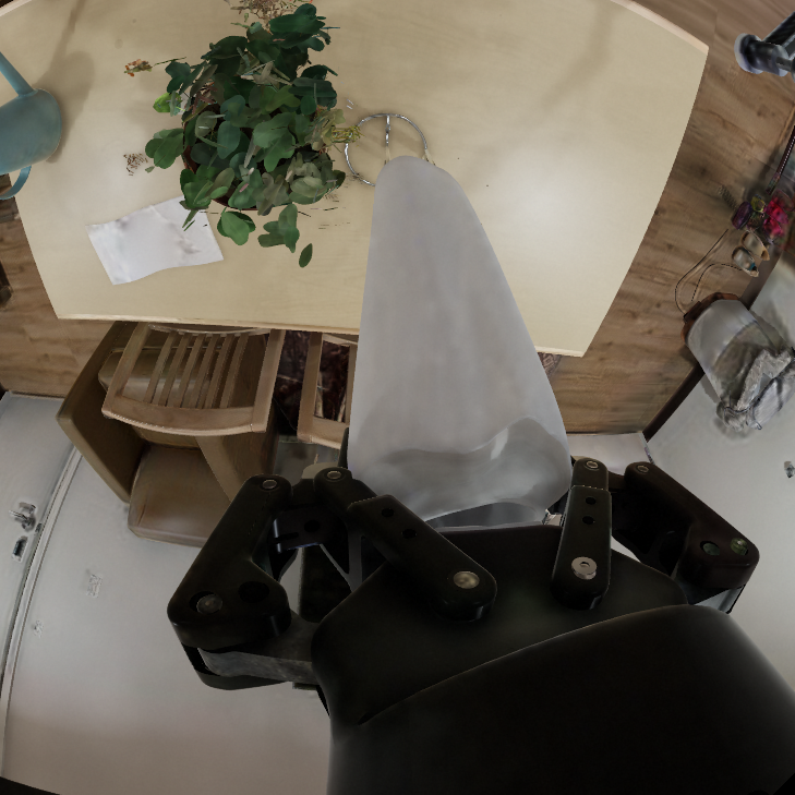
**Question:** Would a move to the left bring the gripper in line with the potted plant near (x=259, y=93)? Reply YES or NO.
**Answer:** YES.

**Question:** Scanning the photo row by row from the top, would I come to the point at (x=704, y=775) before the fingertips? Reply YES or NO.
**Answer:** NO.

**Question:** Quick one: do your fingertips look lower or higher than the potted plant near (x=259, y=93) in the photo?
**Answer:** In the photo, the fingertips appear lower than the potted plant near (x=259, y=93).

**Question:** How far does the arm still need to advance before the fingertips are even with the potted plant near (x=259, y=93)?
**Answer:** The potted plant near (x=259, y=93): 0.280 m.

